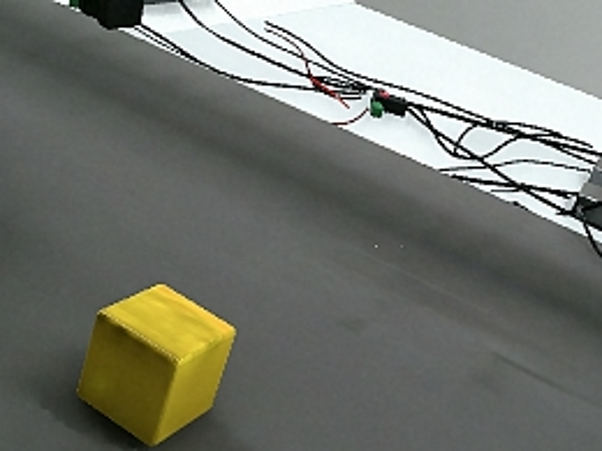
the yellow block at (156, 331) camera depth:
17.4 inches.
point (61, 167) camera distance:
27.3 inches.
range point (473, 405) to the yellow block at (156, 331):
8.7 inches.
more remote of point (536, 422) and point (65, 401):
Point (536, 422).
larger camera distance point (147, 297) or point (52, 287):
Point (52, 287).
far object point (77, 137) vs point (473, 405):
Point (77, 137).
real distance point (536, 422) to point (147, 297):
10.0 inches.
